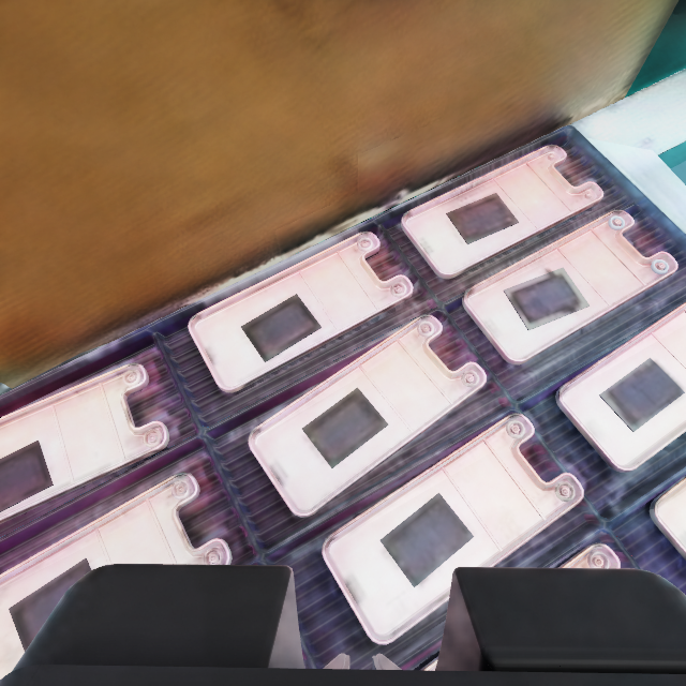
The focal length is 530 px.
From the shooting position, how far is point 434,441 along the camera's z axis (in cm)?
23.2

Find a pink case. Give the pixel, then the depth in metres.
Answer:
(644, 384), 0.236 metres

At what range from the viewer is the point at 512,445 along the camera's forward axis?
0.740 ft

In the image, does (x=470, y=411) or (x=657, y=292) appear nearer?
(x=470, y=411)

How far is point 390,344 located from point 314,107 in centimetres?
10.6

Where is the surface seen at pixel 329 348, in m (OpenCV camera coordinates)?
(-0.006, 0.003, 0.249)

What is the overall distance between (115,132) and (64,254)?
0.186 ft

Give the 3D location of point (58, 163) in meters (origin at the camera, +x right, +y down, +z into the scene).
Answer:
(-0.095, -0.060, 0.178)

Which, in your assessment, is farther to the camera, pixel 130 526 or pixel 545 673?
pixel 130 526

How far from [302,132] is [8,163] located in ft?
0.357

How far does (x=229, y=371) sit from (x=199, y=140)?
98 millimetres

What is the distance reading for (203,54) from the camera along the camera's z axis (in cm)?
17.3

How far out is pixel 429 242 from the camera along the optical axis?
27.0cm

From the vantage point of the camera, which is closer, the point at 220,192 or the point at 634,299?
the point at 220,192

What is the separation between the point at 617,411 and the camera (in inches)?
9.10

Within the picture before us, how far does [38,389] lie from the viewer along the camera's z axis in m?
0.240

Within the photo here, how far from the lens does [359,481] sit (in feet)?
0.735

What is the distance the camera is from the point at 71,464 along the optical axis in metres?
0.225
